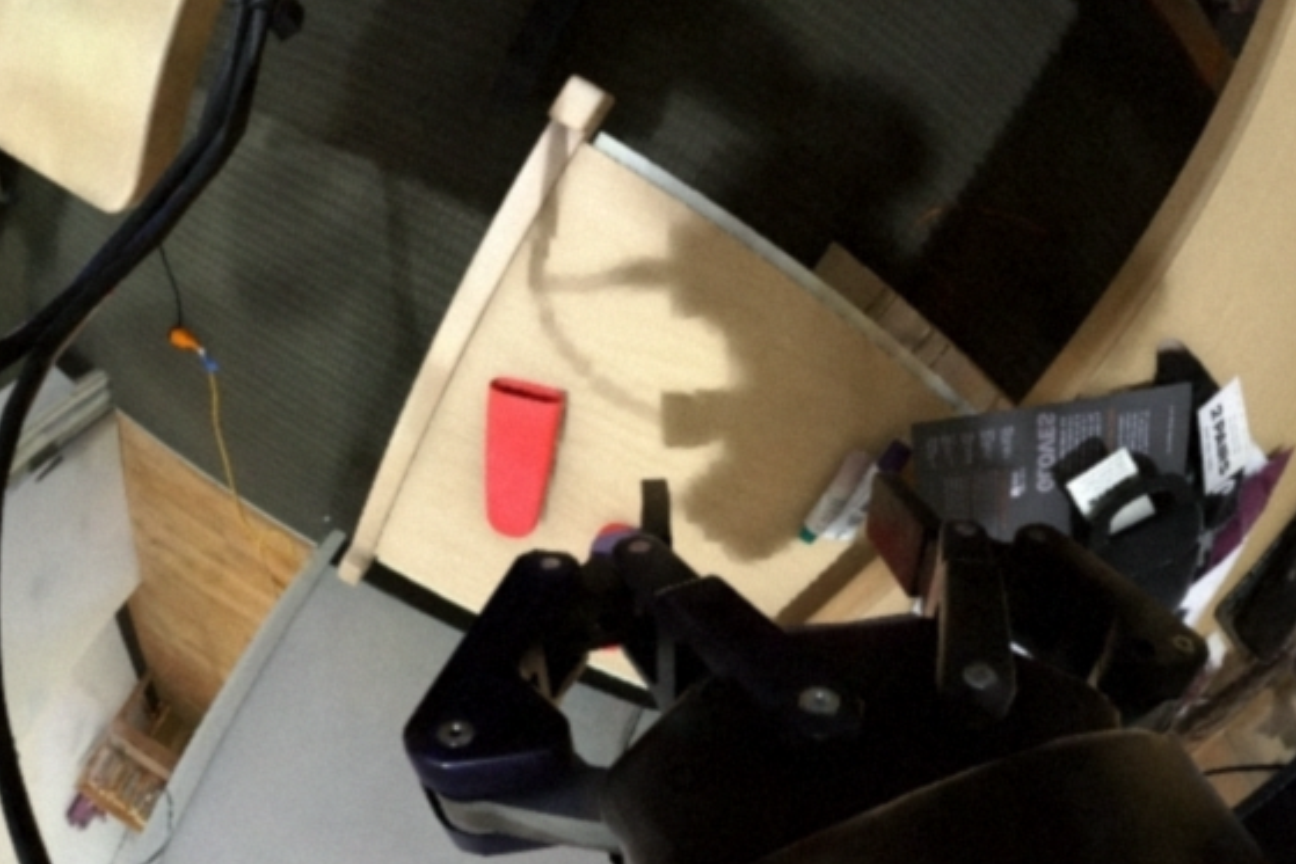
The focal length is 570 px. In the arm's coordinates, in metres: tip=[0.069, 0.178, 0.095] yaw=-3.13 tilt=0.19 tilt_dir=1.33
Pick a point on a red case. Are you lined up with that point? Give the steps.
Red case: pixel (511, 510)
Where the gripper would land: (731, 332)
Gap right in the picture ≈ -0.129 m
Gap up in the picture ≈ -0.107 m
Picture right, in the arm's axes = (cos(yaw), sin(yaw)) = (cos(-3.13), sin(-3.13)) = (-1.000, -0.012)
Picture up, in the arm's axes = (-sin(yaw), cos(yaw)) = (0.012, -1.000)
Move = gap right · picture right + gap up · picture up = -0.129 · (-1.000, -0.012) + (-0.107) · (0.012, -1.000) = (0.128, 0.109) m
New position = tip + move = (0.069, 0.178) + (0.128, 0.109) = (0.197, 0.287) m
Length of the move = √(0.128² + 0.109²) = 0.168 m
Lined up (within 0.02 m)? 0.168 ≥ 0.02, so no
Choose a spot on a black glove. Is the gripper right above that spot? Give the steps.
Black glove: pixel (1165, 545)
Where the gripper would land: (731, 332)
Gap right in the picture ≈ 0.210 m
Gap up in the picture ≈ -0.044 m
Picture right, in the arm's axes = (cos(yaw), sin(yaw)) = (cos(-3.13), sin(-3.13)) = (-1.000, -0.012)
Picture up, in the arm's axes = (-sin(yaw), cos(yaw)) = (0.012, -1.000)
Move = gap right · picture right + gap up · picture up = 0.210 · (-1.000, -0.012) + (-0.044) · (0.012, -1.000) = (-0.211, 0.041) m
New position = tip + move = (0.069, 0.178) + (-0.211, 0.041) = (-0.142, 0.219) m
Length of the move = √((-0.211)² + 0.041²) = 0.215 m
Lined up (within 0.02 m)? 0.215 ≥ 0.02, so no
